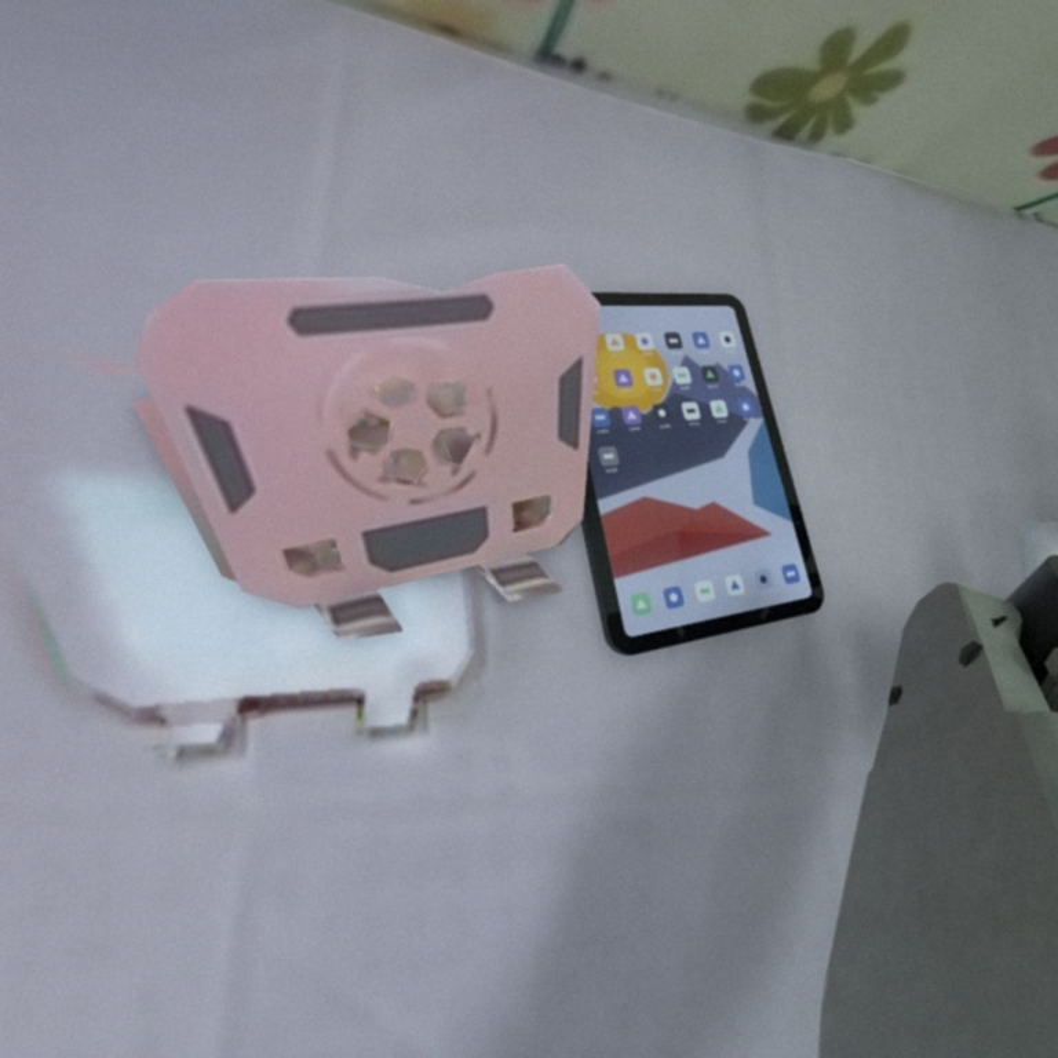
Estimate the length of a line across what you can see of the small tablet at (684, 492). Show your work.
True span ≈ 20.2 cm
Edges: (638, 293), (718, 635)
Apparent span = sqrt((718 - 638)^2 + (635 - 293)^2) = 351 px
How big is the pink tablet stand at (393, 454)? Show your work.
True span ≈ 18.2 cm
Edges: (164, 464), (588, 446)
Apparent span = sqrt((588 - 164)^2 + (464 - 446)^2) = 424 px
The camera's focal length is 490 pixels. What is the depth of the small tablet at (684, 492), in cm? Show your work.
Depth = focal length * true span / apparent span = 490 * 20.2 / 351 = 28.2 cm
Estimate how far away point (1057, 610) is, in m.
0.128
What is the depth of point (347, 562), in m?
0.199
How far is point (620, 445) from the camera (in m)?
0.265
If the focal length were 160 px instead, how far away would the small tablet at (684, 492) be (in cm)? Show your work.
Depth = focal length * true span / apparent span = 160 * 20.2 / 351 = 9.2 cm
